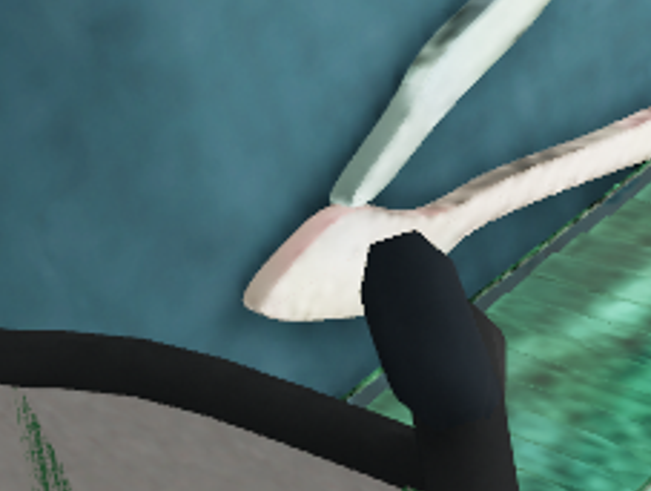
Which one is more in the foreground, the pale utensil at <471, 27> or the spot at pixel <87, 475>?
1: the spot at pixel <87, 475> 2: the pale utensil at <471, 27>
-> 1
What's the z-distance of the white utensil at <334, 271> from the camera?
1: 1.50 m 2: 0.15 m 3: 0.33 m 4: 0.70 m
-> 3
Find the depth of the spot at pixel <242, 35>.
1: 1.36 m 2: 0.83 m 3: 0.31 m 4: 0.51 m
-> 3
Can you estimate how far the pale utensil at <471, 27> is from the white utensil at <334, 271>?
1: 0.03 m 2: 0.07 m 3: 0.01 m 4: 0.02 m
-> 2
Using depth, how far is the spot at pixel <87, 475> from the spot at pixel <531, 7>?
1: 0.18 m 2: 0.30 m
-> 1
